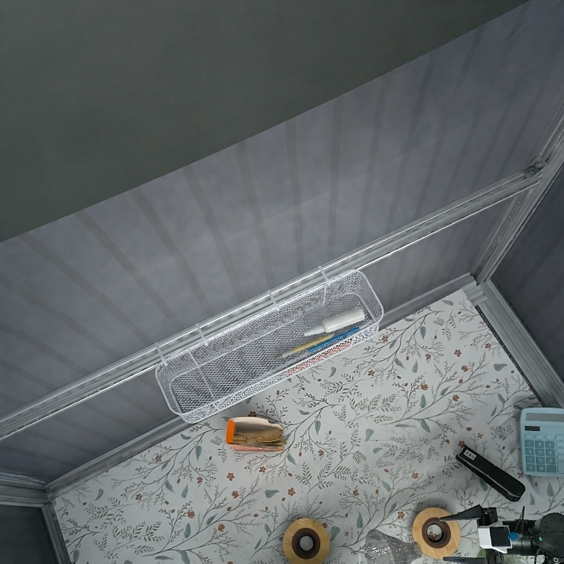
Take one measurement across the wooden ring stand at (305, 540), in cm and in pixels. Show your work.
True span ≈ 10.0 cm
Edge pixels: (282, 540), (329, 540)
Span in pixels = 329 − 282 = 47 px
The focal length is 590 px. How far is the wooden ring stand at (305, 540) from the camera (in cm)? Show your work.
Distance from the camera = focal length × true span / span in pixels = 590 × 10.0 / 47 = 125.5 cm
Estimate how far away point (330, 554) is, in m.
1.272
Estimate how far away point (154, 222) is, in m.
0.650
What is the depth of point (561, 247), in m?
1.152
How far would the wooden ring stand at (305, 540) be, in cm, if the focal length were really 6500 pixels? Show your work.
Distance from the camera = focal length × true span / span in pixels = 6500 × 10.0 / 47 = 1383.0 cm
